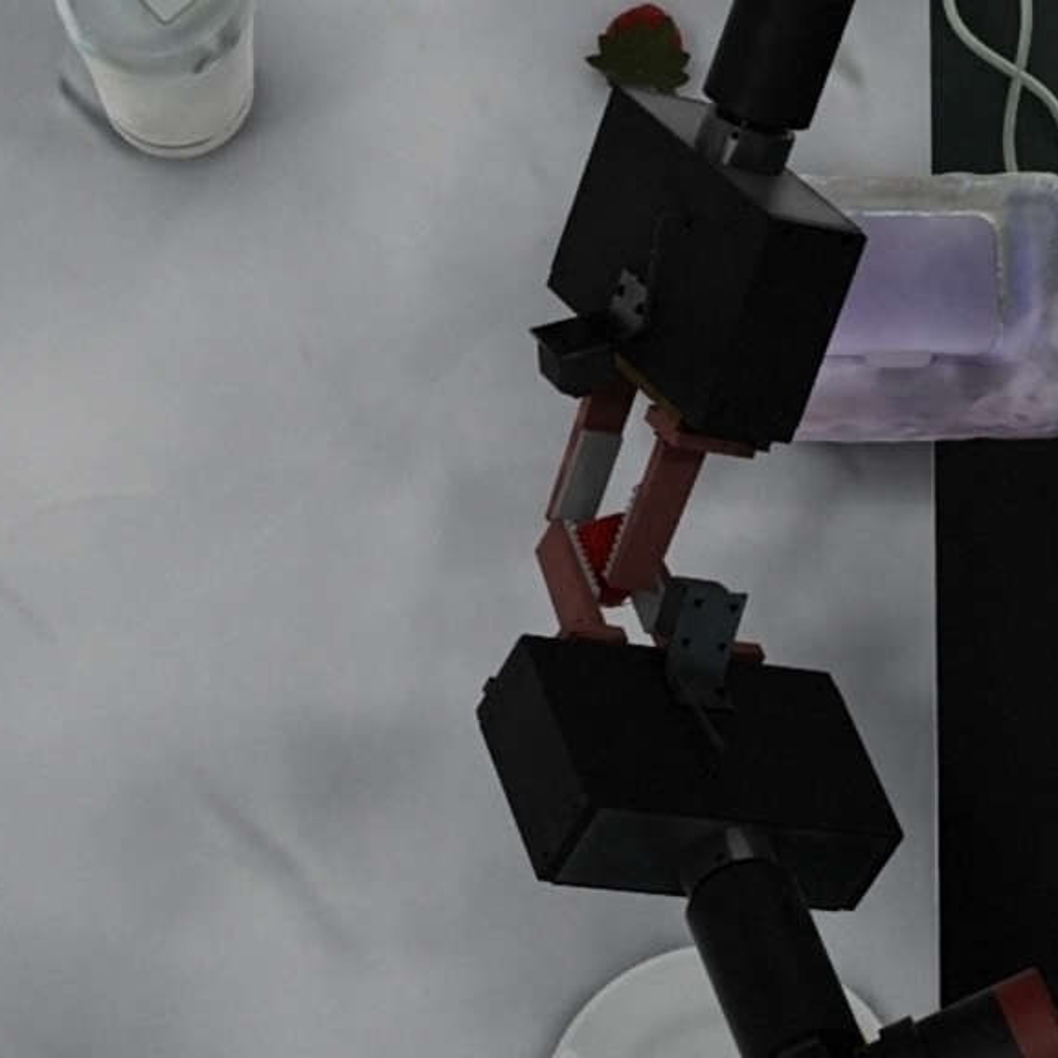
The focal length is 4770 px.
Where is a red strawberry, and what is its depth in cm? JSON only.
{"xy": [649, 57], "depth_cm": 204.2}
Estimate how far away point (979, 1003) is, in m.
1.671
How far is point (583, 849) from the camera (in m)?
1.746
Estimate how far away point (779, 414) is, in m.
1.800
